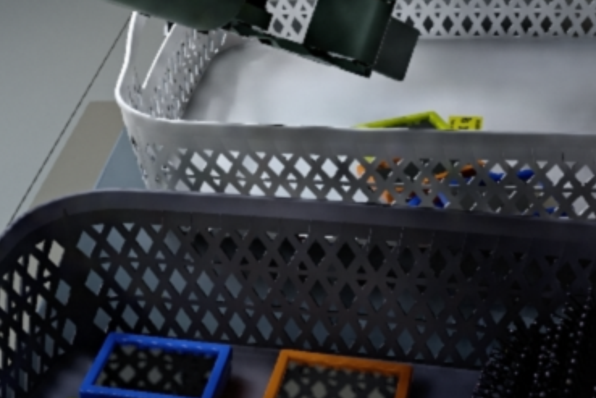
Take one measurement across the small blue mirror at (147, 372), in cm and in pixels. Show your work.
Physical size ~ 5.3 cm
Edge pixels: (92, 365), (222, 382)
Size in pixels = sqrt((222 - 92)**2 + (382 - 365)**2) = 131 px
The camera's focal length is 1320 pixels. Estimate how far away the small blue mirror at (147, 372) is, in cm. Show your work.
Distance = focal length * physical size / size in pixels = 1320 * 5.3 / 131 = 53.4 cm
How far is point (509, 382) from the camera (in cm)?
48.7
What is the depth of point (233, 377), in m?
0.538
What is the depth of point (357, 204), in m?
0.525
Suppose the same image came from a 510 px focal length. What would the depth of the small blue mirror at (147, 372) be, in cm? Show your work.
Distance = focal length * physical size / size in pixels = 510 * 5.3 / 131 = 20.6 cm
